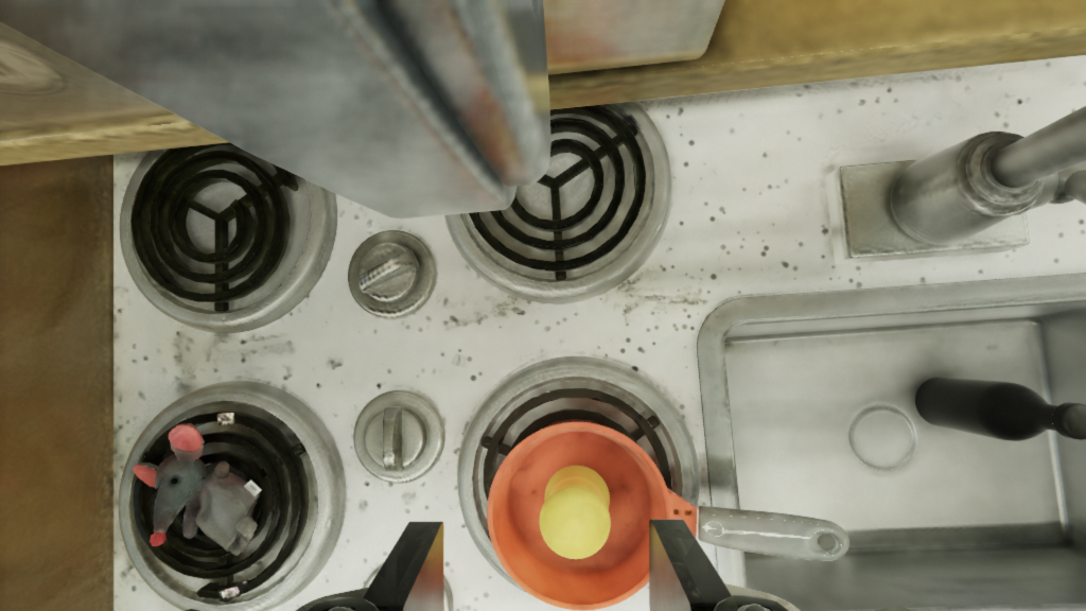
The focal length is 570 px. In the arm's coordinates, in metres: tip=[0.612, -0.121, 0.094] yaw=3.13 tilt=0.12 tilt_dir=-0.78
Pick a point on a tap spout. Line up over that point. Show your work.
Tap spout: at (1010, 166)
Going straight down, the gripper lands at: (573, 439)
Offset right in the picture: about 0.181 m
Offset up in the picture: about 0.122 m
Picture right, in the arm's axes = (cos(yaw), sin(yaw)) = (cos(3.13), sin(3.13)) = (-1.000, 0.012)
Picture up, in the arm's axes = (-sin(yaw), cos(yaw)) = (-0.012, -1.000)
Move = offset right * picture right + offset up * picture up = 0.181 * (-1.000, 0.012) + 0.122 * (-0.012, -1.000) = (-0.182, -0.120) m
Goal = tip + move = (0.612, -0.121) + (-0.182, -0.120) = (0.430, -0.241) m
Distance to move = sqrt((-0.182)^2 + (-0.120)^2) = 0.218 m
Lined up before the move (within 0.02 m)? 0.218 >= 0.02, so no
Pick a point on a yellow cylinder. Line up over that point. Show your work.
Yellow cylinder: at (566, 527)
Going straight down, the gripper lands at: (573, 439)
Offset right in the picture: about -0.002 m
Offset up in the picture: about -0.031 m
Picture right, in the arm's axes = (cos(yaw), sin(yaw)) = (cos(3.13), sin(3.13)) = (-1.000, 0.012)
Picture up, in the arm's axes = (-sin(yaw), cos(yaw)) = (-0.012, -1.000)
Move = offset right * picture right + offset up * picture up = -0.002 * (-1.000, 0.012) + (-0.031) * (-0.012, -1.000) = (0.002, 0.031) m
Goal = tip + move = (0.612, -0.121) + (0.002, 0.031) = (0.614, -0.090) m
Distance to move = sqrt(0.002^2 + 0.031^2) = 0.031 m
Lined up before the move (within 0.02 m)? 0.031 >= 0.02, so no
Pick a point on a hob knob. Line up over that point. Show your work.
Hob knob: at (388, 268)
Going straight down, the gripper lands at: (573, 439)
Offset right in the picture: about -0.103 m
Offset up in the picture: about 0.094 m
Picture right, in the arm's axes = (cos(yaw), sin(yaw)) = (cos(3.13), sin(3.13)) = (-1.000, 0.012)
Picture up, in the arm's axes = (-sin(yaw), cos(yaw)) = (-0.012, -1.000)
Move = offset right * picture right + offset up * picture up = -0.103 * (-1.000, 0.012) + 0.094 * (-0.012, -1.000) = (0.102, -0.095) m
Goal = tip + move = (0.612, -0.121) + (0.102, -0.095) = (0.714, -0.216) m
Distance to move = sqrt(0.102^2 + (-0.095)^2) = 0.139 m
Lined up before the move (within 0.02 m)? 0.139 >= 0.02, so no
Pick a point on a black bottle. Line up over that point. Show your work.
Black bottle: at (990, 405)
Going straight down, the gripper lands at: (573, 439)
Offset right in the picture: about 0.222 m
Offset up in the picture: about 0.017 m
Picture right, in the arm's axes = (cos(yaw), sin(yaw)) = (cos(3.13), sin(3.13)) = (-1.000, 0.012)
Picture up, in the arm's axes = (-sin(yaw), cos(yaw)) = (-0.012, -1.000)
Move = offset right * picture right + offset up * picture up = 0.222 * (-1.000, 0.012) + 0.017 * (-0.012, -1.000) = (-0.222, -0.014) m
Goal = tip + move = (0.612, -0.121) + (-0.222, -0.014) = (0.390, -0.135) m
Distance to move = sqrt((-0.222)^2 + (-0.014)^2) = 0.222 m
Lined up before the move (within 0.02 m)? 0.222 >= 0.02, so no
